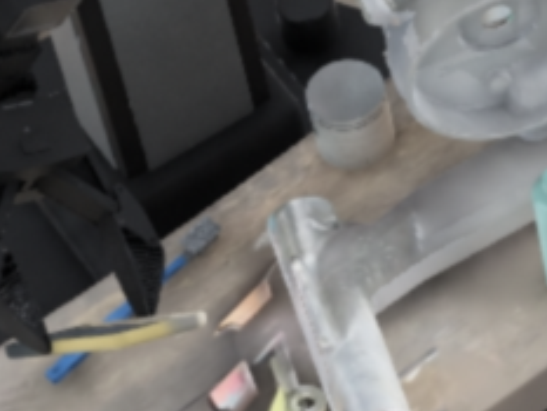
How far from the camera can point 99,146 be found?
9.775ft

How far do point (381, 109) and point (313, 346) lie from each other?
20.5 cm

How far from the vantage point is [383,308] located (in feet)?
8.19

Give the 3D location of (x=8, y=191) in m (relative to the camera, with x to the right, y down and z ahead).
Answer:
(-0.172, -0.009, 2.280)

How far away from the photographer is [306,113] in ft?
10.10

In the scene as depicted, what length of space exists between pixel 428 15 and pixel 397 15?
0.082 ft

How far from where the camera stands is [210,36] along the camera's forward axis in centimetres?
288.9

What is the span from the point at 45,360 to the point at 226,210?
0.583 ft

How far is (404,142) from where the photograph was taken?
2602mm

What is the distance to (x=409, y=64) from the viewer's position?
7.915 ft

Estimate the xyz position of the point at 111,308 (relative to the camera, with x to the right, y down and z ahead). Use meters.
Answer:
(-0.117, 0.075, 2.551)

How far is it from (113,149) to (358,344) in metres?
0.56

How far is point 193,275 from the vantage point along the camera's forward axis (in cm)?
255.8

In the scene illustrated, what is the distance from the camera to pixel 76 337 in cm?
224.7
